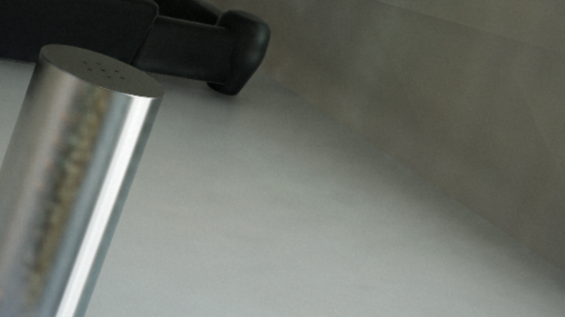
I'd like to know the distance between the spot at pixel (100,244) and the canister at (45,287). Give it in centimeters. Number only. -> 1.7
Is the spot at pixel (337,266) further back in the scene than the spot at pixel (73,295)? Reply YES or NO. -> YES
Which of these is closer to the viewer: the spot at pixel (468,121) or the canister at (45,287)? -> canister at (45,287)
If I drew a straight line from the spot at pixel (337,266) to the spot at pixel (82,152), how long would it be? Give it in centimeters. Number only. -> 22.5
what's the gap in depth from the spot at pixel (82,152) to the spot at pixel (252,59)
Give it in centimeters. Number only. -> 37.0
